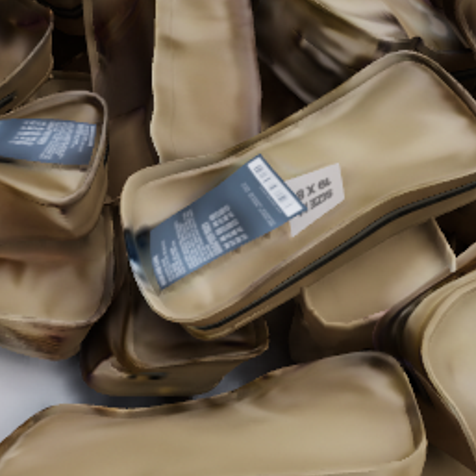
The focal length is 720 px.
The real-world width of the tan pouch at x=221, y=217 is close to 0.079 m.
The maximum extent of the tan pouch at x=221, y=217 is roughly 0.190 m.
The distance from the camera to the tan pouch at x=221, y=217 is 0.349 m.
